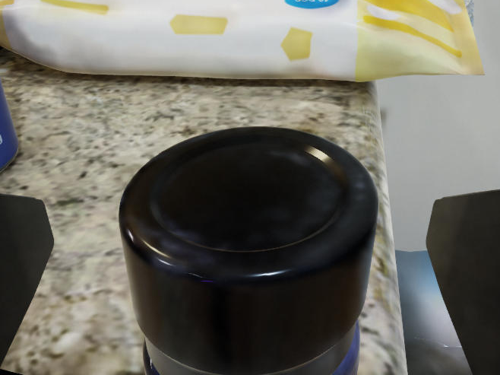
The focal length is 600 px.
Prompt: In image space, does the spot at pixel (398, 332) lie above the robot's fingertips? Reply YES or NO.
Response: NO

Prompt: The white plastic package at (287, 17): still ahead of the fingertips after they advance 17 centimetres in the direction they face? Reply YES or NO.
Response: YES

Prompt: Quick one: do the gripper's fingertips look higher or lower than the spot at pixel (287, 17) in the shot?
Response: lower

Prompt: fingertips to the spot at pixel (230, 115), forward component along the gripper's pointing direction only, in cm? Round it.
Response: roughly 22 centimetres

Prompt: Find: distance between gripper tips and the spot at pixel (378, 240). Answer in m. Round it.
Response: roughly 0.16 metres

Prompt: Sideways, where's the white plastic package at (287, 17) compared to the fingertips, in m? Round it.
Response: 0.02 metres to the right

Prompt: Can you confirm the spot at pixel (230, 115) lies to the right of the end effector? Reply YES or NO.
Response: NO

